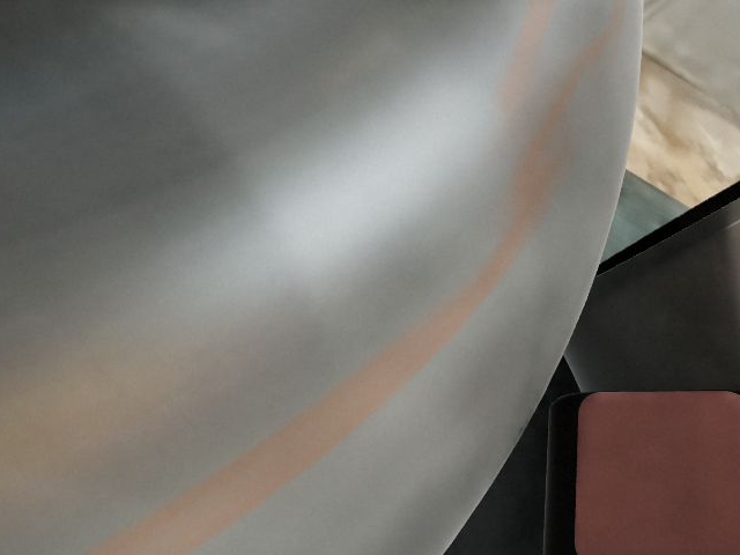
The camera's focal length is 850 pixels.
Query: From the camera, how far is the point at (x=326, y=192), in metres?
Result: About 0.080 metres.
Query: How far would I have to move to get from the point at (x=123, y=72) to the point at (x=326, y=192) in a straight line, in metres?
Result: I'd say 0.021 metres.
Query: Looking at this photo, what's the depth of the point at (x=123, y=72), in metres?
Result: 0.075 metres or so.
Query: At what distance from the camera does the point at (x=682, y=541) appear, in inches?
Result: It's roughly 3.9 inches from the lens.
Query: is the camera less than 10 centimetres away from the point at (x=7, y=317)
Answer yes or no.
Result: Yes.
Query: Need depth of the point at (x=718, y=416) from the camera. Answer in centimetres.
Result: Roughly 10.3 centimetres from the viewpoint.
